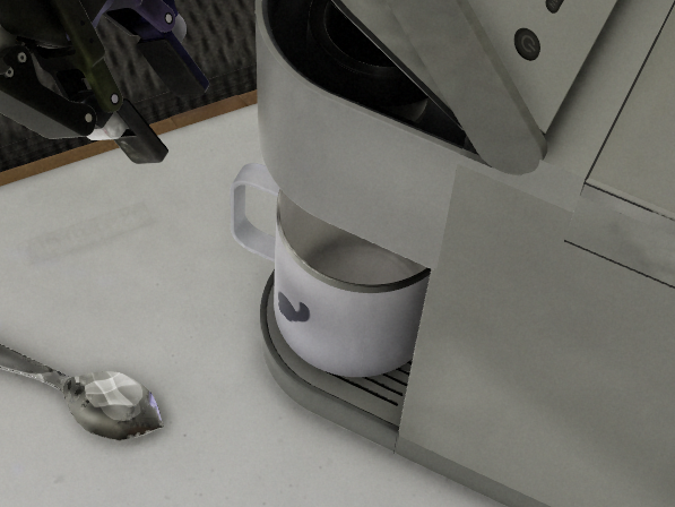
Estimate the distance between the camera and the silver spoon at column 96, row 398.
1) 1.42 m
2) 5.18 m
3) 0.74 m
4) 2.71 m
3
Estimate how far from the lens pixel column 80, row 117 is.
1) 0.97 m
2) 0.61 m
2
how far is pixel column 318, row 362 from the silver spoon at column 96, row 398 in real life
1) 0.13 m
2) 0.04 m
3) 0.07 m
1
